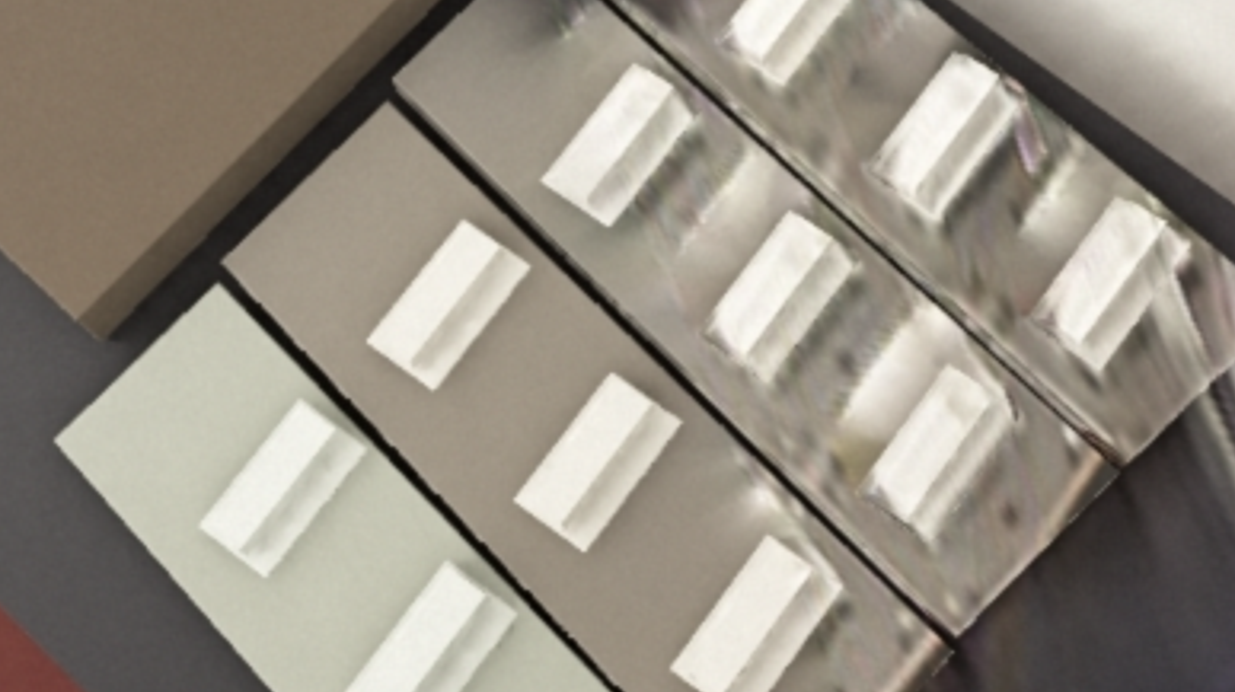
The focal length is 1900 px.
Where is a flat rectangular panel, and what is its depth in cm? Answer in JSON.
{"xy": [1048, 301], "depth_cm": 71.6}
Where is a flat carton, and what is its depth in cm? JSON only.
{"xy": [59, 84], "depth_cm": 76.2}
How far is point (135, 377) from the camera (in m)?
0.74
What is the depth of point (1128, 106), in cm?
85.5
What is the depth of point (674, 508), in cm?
70.9
